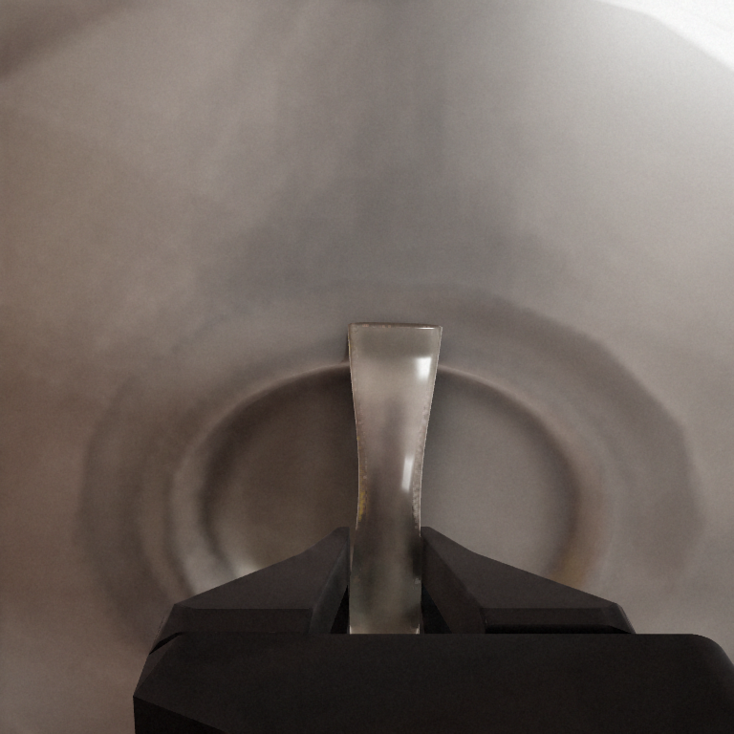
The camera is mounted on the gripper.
The camera depth at the surface at column 590, row 582 is 186mm.
In this image, the depth of the surface at column 306, row 213 is roughly 135mm.
Along the camera's viewing axis, the surface at column 162, row 289 is 143mm out.
Of the surface at column 417, row 464 and the surface at column 43, row 624, the one nearer the lens is the surface at column 417, row 464.
The distance between the lens and the surface at column 364, row 178 is 131mm.
